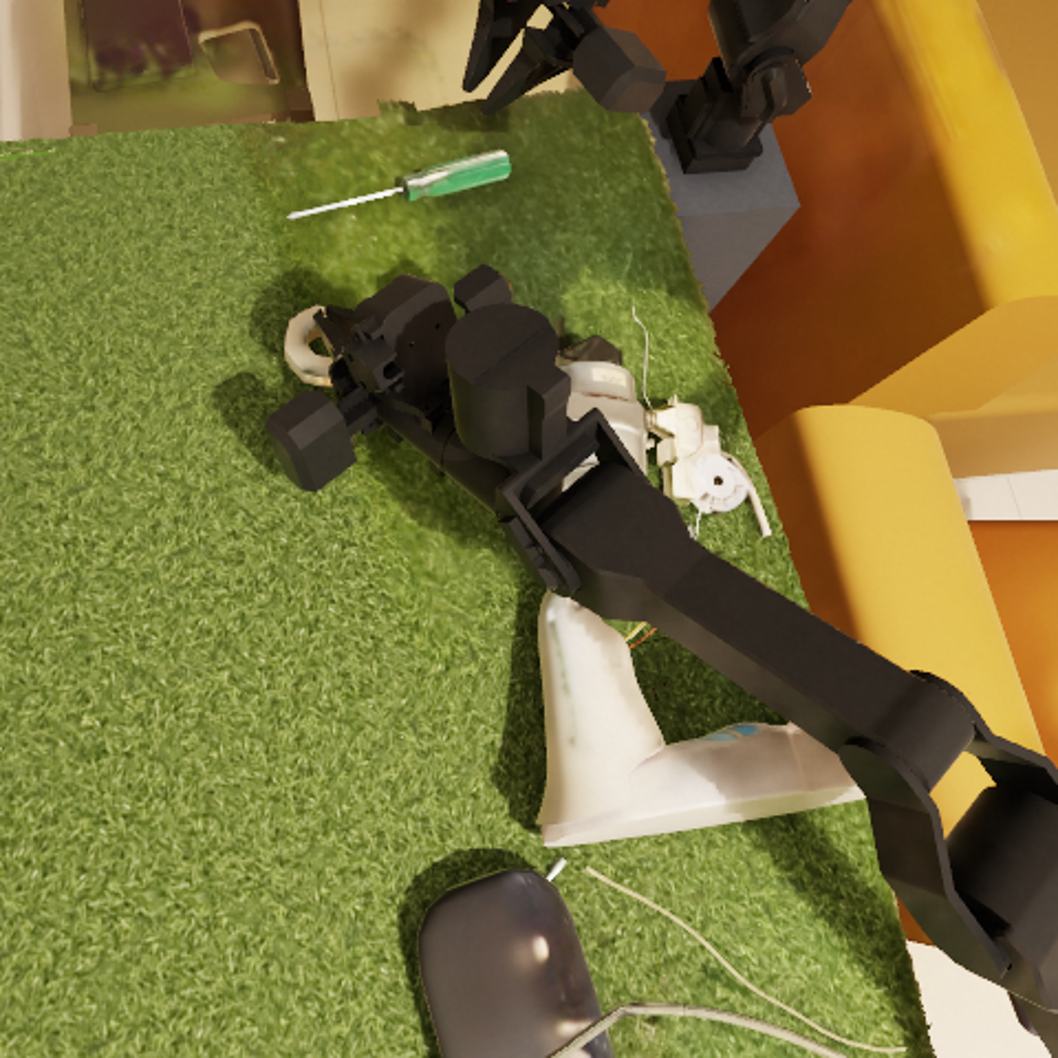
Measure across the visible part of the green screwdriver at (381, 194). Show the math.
True size ~ 18.4 cm
Edge pixels: (286, 218), (509, 162)
Size in pixels = sqrt((509 - 286)**2 + (218 - 162)**2) = 230 px
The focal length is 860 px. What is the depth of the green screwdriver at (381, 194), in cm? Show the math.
Distance from the camera = focal length * true size / size in pixels = 860 * 18.4 / 230 = 68.8 cm
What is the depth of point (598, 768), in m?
0.51
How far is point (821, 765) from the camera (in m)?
0.52
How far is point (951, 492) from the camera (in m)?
0.80
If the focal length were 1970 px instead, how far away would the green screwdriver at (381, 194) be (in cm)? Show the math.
Distance from the camera = focal length * true size / size in pixels = 1970 * 18.4 / 230 = 157.6 cm
